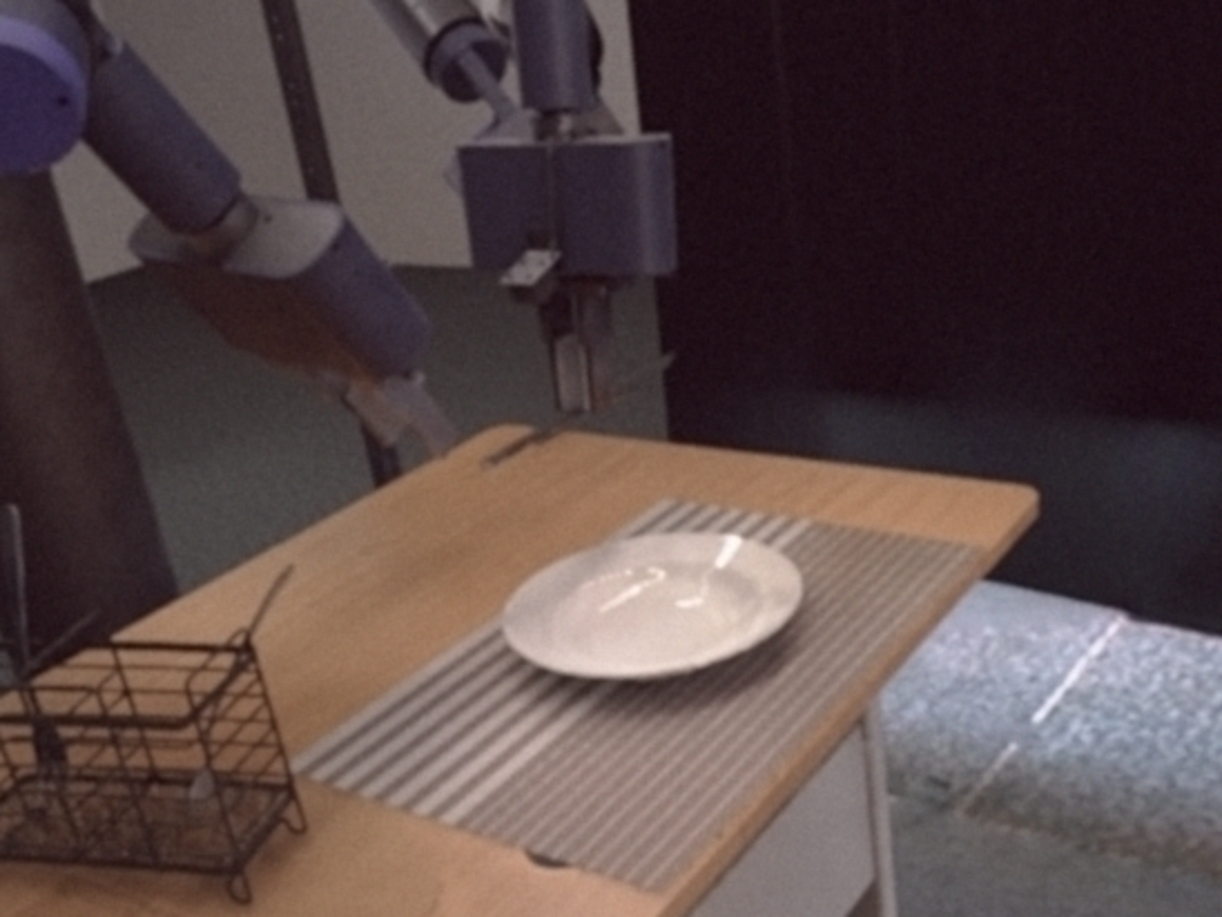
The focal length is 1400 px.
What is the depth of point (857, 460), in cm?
240.4
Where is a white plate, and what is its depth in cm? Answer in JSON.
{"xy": [616, 605], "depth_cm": 103.3}
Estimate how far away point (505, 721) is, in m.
0.922
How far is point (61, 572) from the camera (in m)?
1.196
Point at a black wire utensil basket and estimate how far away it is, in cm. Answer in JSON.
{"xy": [27, 717], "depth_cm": 74.5}
